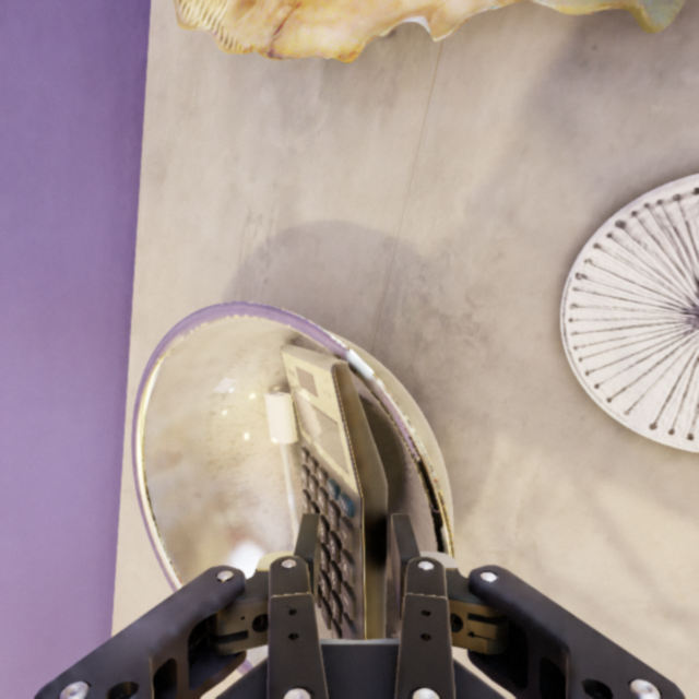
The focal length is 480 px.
From the camera's point of view, is the calculator @ (346, 458) or the white adapter @ (277, 417) farther away? Use a full sentence.
Answer:
For the white adapter @ (277, 417) versus the calculator @ (346, 458), the deeper object is the white adapter.
Find the depth of the point at (404, 482). Measure in meters. Use a full sentence.
Answer:
Relative to the camera, the point at (404, 482) sits at a depth of 0.265 m.
Give the depth of the point at (40, 49) relative to the camera. Measure in meters. Use a full sentence.
Answer:
In this image, the depth of the point at (40, 49) is roughly 0.298 m.
Tell which is farther away: the point at (653, 642) or the point at (291, 689). Use a full sentence.
Answer:
Given the point at (653, 642) and the point at (291, 689), the farther one from the lens is the point at (653, 642).
Which is more close to camera, the point at (316, 363) or the point at (218, 510)? Use a full sentence.
Answer:
In the comparison between the point at (316, 363) and the point at (218, 510), the closer to the camera is the point at (316, 363).
What is the depth value of the point at (627, 410) in meters? Use a full sentence.
Answer:
Relative to the camera, the point at (627, 410) sits at a depth of 0.192 m.
